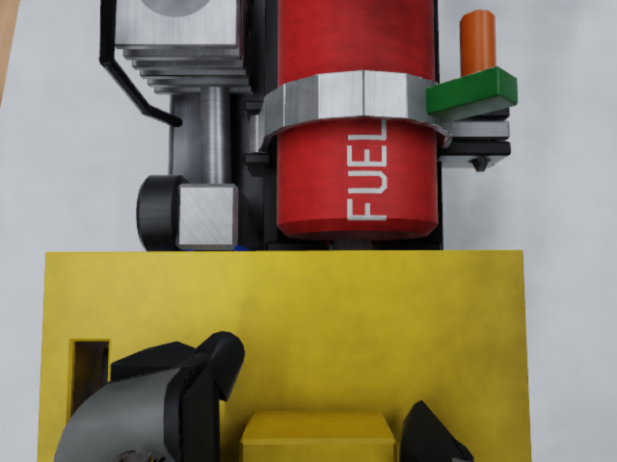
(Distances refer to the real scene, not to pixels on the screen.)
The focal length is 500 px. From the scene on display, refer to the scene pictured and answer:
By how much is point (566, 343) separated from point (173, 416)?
30.3 centimetres

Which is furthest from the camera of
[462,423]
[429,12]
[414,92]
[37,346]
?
[37,346]

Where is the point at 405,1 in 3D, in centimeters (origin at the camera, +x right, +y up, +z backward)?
(3.5, 8.3, -18.0)

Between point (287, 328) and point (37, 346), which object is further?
point (37, 346)

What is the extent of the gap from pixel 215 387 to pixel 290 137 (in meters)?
0.104

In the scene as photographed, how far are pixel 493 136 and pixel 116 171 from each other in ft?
0.785

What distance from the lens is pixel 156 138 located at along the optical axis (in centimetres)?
33.3

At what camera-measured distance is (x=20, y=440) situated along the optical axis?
0.316 metres

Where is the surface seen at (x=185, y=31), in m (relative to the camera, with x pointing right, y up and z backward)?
(-0.048, 0.077, -0.193)

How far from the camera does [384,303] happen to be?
0.456ft

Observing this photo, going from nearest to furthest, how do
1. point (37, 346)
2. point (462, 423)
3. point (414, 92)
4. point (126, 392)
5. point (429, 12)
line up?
point (126, 392), point (462, 423), point (414, 92), point (429, 12), point (37, 346)

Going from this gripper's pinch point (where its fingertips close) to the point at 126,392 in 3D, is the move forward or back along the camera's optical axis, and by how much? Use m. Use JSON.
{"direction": "back", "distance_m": 0.042}

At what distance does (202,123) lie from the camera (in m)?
0.235

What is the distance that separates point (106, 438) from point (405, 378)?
0.081 m

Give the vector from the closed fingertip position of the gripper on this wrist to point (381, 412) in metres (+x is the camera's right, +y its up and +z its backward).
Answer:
(0.018, 0.004, -0.005)

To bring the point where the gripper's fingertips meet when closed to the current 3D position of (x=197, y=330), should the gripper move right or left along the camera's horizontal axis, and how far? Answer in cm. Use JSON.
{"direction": "left", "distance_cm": 3.3}

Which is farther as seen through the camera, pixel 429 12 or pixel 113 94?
pixel 113 94

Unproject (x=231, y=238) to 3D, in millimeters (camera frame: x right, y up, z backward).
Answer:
(-32, -3, -207)

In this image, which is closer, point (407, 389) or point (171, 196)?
point (407, 389)

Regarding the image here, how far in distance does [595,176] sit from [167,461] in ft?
1.093

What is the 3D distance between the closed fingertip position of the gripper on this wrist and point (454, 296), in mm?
53

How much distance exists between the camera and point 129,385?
0.092 m

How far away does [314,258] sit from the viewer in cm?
14.0

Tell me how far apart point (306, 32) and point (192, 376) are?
13.3 cm

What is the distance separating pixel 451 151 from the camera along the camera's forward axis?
0.677ft

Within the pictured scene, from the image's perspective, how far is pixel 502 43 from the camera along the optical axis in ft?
1.106

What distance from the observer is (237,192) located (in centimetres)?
21.0
